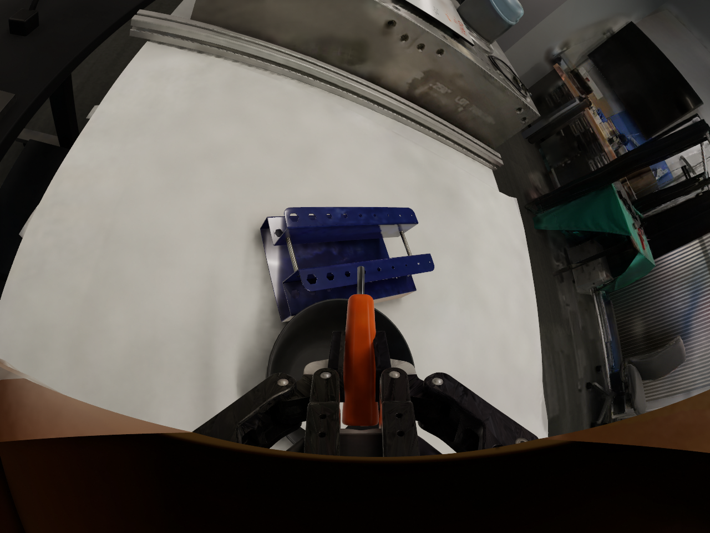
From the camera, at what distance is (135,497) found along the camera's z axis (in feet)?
0.055

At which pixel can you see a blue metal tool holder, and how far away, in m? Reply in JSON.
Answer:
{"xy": [327, 266], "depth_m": 0.341}

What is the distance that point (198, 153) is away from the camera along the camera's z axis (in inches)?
15.57

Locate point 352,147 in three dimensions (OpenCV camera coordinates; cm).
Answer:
(-0.4, -20.6, 55.2)

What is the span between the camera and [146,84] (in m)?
0.383

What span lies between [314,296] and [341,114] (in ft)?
1.224

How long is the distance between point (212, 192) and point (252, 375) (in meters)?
0.229

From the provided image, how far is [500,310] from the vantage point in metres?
0.606

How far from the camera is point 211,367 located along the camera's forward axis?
0.316m

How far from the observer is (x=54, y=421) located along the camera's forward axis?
11mm

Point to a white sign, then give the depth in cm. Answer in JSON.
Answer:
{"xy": [431, 9], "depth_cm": 51.3}

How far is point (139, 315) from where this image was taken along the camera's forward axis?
295mm

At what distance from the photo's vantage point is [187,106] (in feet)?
1.344

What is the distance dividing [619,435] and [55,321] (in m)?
0.387

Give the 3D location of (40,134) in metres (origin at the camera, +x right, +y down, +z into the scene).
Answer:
(-1.316, -0.553, 0.864)

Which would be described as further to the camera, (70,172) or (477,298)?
(477,298)

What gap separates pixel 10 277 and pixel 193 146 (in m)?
0.288

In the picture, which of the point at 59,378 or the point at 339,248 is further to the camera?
the point at 339,248

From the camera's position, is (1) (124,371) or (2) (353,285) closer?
(1) (124,371)
